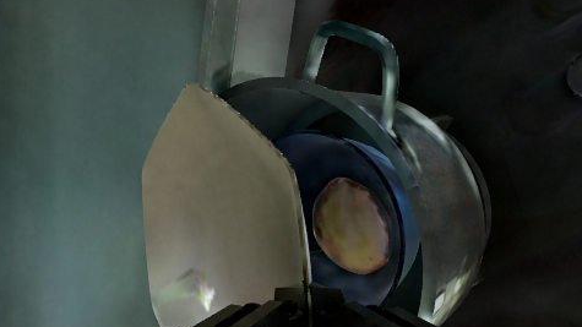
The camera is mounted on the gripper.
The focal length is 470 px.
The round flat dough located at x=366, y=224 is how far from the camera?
about 43.0 centimetres
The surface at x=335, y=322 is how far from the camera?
about 15.8 centimetres
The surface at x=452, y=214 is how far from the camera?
about 32.9 centimetres
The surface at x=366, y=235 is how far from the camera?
about 43.1 centimetres
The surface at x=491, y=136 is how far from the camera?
about 45.8 centimetres
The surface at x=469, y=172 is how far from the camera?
about 38.8 centimetres
